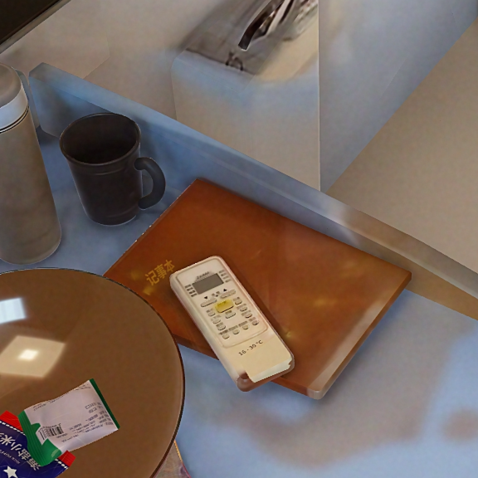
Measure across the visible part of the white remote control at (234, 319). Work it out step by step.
Real span ~ 5.6 cm
Edges: (205, 339), (256, 305)
Span in pixels = sqrt((256 - 205)**2 + (339 - 305)**2) = 61 px
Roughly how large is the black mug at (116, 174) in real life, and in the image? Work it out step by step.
Real span ~ 11.5 cm
Edges: (92, 113), (134, 218)
Span in pixels = sqrt((134 - 92)**2 + (218 - 113)**2) = 113 px
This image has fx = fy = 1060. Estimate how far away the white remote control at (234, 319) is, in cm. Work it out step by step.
Distance from the camera = focal length * real span / span in pixels = 1060 * 5.6 / 61 = 97.3 cm
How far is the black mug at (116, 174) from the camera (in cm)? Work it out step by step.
Distance from the camera = focal length * real span / span in pixels = 1060 * 11.5 / 113 = 107.9 cm
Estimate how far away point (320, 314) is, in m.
0.98
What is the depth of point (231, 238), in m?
1.05
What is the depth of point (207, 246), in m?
1.04
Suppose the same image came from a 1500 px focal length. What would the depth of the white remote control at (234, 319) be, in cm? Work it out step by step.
Distance from the camera = focal length * real span / span in pixels = 1500 * 5.6 / 61 = 137.7 cm
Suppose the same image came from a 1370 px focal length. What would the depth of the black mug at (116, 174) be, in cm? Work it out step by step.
Distance from the camera = focal length * real span / span in pixels = 1370 * 11.5 / 113 = 139.4 cm
